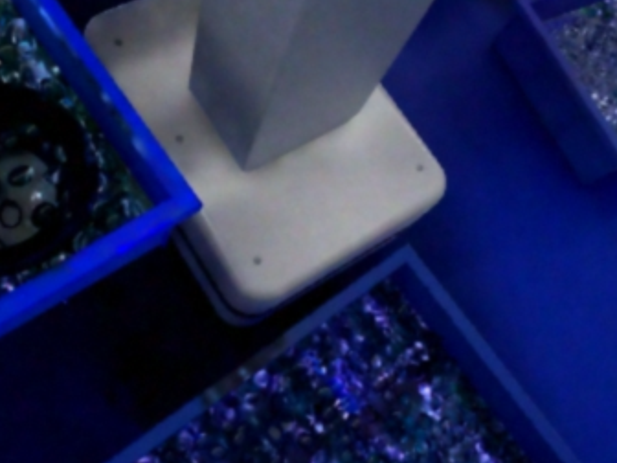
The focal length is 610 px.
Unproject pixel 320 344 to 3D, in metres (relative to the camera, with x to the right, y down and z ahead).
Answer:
(0.014, 0.171, 0.933)

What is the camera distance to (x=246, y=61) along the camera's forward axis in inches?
27.61

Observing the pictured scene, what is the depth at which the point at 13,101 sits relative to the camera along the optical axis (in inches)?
22.99

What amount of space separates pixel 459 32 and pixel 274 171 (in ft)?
2.65

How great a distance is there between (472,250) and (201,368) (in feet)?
2.00

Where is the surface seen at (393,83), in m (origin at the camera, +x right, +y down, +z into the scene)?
(0.183, -0.328, 1.403)

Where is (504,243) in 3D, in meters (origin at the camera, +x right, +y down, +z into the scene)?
(0.402, 0.026, 1.336)

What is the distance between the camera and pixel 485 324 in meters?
1.26

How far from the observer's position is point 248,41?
2.215 feet

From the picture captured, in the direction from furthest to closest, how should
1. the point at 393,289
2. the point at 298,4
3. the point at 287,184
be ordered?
1. the point at 393,289
2. the point at 287,184
3. the point at 298,4

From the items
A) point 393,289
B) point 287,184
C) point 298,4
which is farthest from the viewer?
point 393,289

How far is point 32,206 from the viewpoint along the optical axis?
589mm

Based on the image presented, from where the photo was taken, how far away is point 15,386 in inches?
38.63

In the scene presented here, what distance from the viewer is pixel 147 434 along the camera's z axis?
75.8cm

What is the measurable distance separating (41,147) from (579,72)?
50.74 inches

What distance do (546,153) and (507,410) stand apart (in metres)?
0.71

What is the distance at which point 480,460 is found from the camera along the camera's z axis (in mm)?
943

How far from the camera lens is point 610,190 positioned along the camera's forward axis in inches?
57.47

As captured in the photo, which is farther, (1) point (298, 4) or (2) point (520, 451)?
(2) point (520, 451)

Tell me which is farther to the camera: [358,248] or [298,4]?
[358,248]

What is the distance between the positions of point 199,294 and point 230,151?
0.35m

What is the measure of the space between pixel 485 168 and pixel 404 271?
0.53 m
